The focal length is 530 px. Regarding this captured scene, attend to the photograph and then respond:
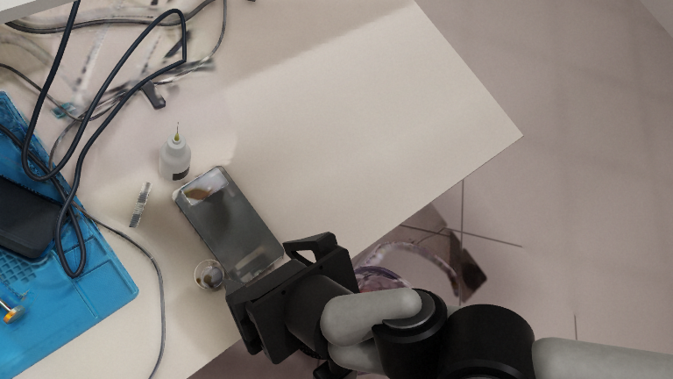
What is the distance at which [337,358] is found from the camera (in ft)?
1.349

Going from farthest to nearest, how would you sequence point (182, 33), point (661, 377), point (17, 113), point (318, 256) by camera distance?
1. point (182, 33)
2. point (17, 113)
3. point (318, 256)
4. point (661, 377)

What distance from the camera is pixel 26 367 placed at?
20.98 inches

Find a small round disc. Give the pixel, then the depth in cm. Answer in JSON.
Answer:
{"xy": [212, 275], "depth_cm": 61.3}

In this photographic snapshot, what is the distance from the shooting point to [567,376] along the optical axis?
12.77 inches

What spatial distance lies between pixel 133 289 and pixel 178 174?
0.141 m

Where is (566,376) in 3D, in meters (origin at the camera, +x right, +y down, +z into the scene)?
(0.142, 0.115, 0.324)

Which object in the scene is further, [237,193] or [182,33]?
[182,33]

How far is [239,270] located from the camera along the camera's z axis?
0.628m

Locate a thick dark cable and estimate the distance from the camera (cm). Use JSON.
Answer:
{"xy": [26, 144], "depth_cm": 56.3}

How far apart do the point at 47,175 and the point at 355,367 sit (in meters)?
0.394

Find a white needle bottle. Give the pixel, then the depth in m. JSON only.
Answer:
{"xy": [172, 170], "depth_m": 0.618}

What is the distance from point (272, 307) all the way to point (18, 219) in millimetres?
334

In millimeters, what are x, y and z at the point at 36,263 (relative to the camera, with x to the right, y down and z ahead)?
(-325, 80, 570)

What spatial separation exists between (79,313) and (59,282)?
4.1 cm

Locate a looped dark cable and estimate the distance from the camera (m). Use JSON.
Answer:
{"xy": [94, 23], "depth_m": 0.689}

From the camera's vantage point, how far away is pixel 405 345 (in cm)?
36.6

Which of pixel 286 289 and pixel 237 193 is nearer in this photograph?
pixel 286 289

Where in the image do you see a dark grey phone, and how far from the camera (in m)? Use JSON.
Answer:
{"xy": [252, 245], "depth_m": 0.645}

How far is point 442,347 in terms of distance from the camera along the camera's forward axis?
35.9 cm

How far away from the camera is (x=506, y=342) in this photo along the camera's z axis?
33.6 cm

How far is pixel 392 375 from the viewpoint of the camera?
1.281ft
